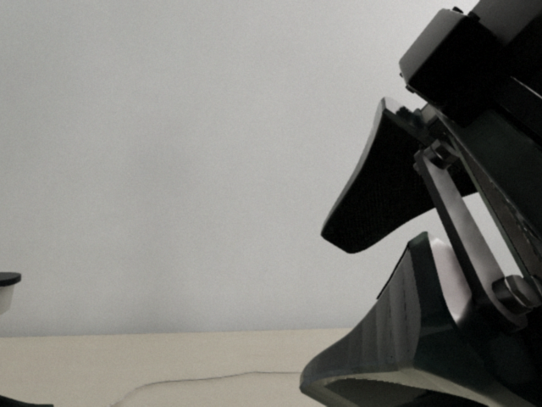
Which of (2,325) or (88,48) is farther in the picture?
(88,48)

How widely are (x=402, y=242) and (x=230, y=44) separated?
2.010ft

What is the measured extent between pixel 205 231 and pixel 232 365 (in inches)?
10.69

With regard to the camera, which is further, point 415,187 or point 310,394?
point 415,187

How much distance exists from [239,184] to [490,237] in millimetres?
656

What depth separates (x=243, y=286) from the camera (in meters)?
0.642

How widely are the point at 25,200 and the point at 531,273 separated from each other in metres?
0.727

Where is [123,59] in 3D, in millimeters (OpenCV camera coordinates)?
(-315, -305, 642)

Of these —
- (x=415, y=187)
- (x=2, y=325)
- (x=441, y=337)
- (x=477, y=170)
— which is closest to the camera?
(x=441, y=337)

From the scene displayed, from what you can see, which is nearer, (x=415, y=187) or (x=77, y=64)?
(x=415, y=187)

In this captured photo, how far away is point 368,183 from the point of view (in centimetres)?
13.8

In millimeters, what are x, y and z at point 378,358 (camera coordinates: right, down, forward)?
(22, 31, 62)

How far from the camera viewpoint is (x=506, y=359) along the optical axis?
45 mm

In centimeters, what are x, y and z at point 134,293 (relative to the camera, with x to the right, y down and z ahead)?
(-26.9, 17.7, 59.3)

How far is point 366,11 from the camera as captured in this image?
0.794 meters

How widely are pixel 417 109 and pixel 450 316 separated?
11.4cm

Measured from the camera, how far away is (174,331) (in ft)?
1.975

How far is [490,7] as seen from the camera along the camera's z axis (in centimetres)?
7.0

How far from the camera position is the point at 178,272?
616 millimetres

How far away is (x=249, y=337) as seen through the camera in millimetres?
591

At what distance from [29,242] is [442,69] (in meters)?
0.708

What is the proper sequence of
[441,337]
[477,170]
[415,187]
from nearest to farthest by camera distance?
[441,337] < [477,170] < [415,187]

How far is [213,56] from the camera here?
2.257 ft
